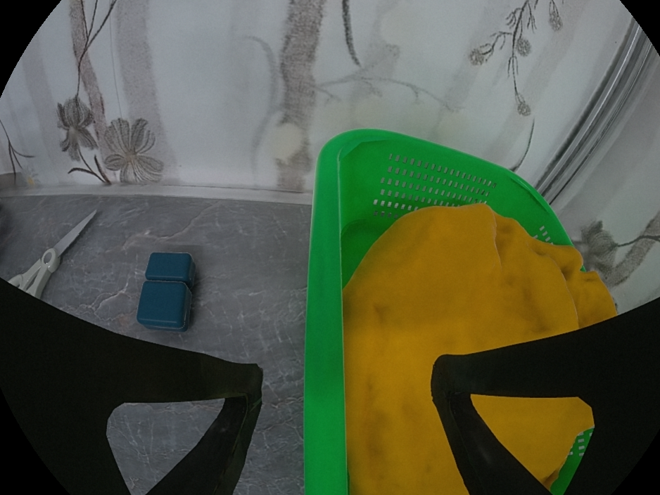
- Say the depth of the green basket at (352, 219).
- approximately 10.0 inches
- What's the z-distance of the white scissors at (52, 266) from the camera?
- approximately 6.0 inches
- How far is the dark blue small case at (176, 282) from where the picture was taken?
- approximately 6.7 inches
